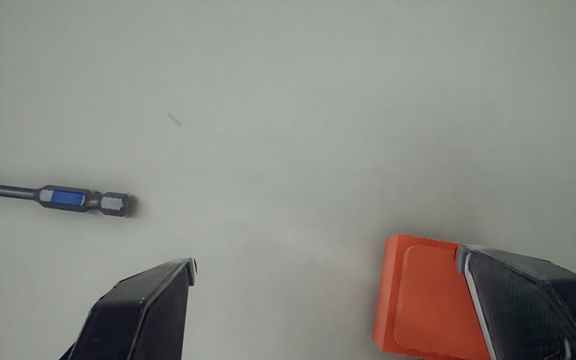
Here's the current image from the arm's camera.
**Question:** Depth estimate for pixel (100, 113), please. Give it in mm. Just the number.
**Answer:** 175

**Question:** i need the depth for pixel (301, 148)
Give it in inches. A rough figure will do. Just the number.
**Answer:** 7

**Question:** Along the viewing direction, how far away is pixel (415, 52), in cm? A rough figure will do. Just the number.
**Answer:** 18

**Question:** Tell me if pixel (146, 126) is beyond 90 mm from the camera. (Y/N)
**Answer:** Y

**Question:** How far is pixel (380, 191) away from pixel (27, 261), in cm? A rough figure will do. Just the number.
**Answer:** 11

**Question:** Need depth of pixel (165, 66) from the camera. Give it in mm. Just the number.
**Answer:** 177

